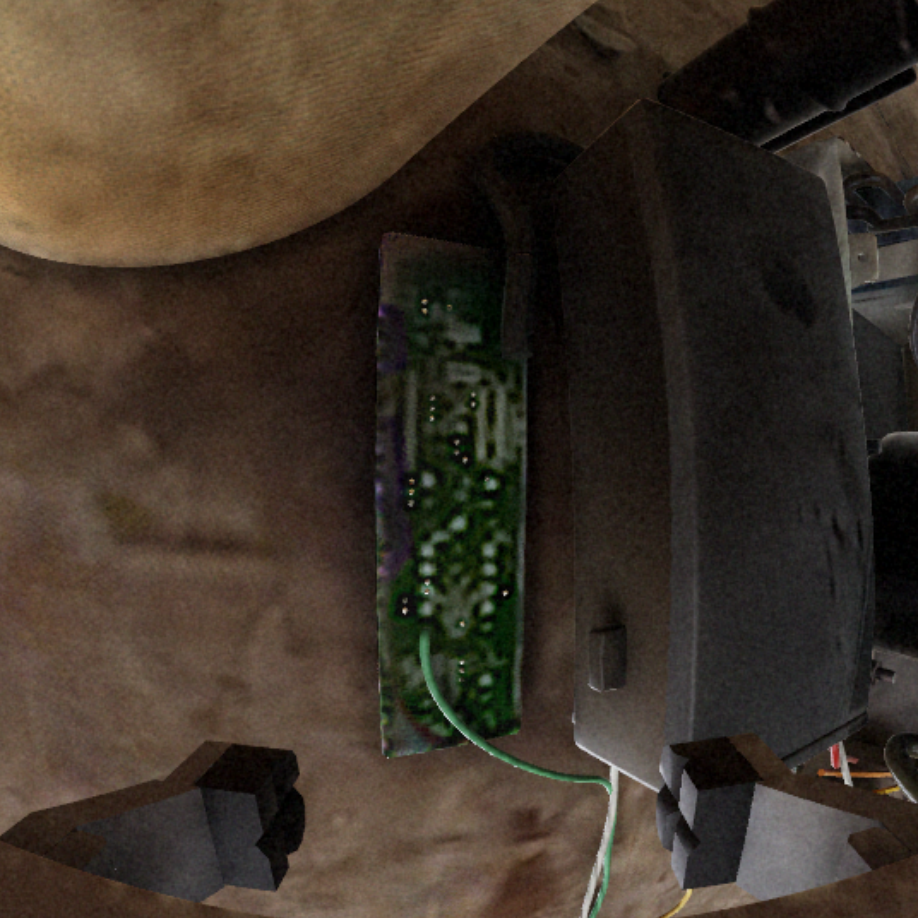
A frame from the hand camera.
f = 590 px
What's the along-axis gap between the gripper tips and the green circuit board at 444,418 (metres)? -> 0.065 metres or so.
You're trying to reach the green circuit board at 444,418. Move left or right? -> Left.
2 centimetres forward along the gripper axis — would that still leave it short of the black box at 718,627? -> Yes.
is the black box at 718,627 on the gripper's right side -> Yes.
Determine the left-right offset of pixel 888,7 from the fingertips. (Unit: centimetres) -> 12.0 centimetres right or so.
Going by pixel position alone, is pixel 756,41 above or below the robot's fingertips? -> Pixel 756,41 appears above the robot's fingertips in the image.
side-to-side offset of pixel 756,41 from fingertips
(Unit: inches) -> From here, 3.5 inches right.
